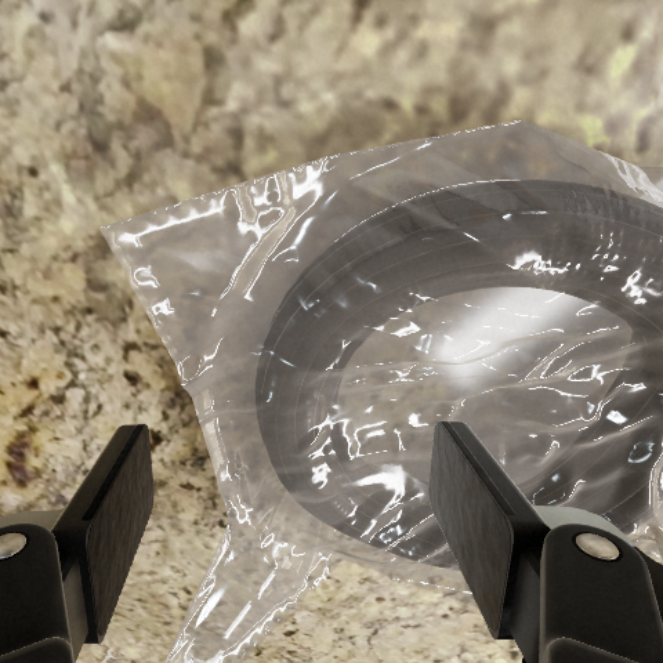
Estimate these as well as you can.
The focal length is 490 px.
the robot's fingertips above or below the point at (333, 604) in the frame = above
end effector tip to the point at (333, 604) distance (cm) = 15.7
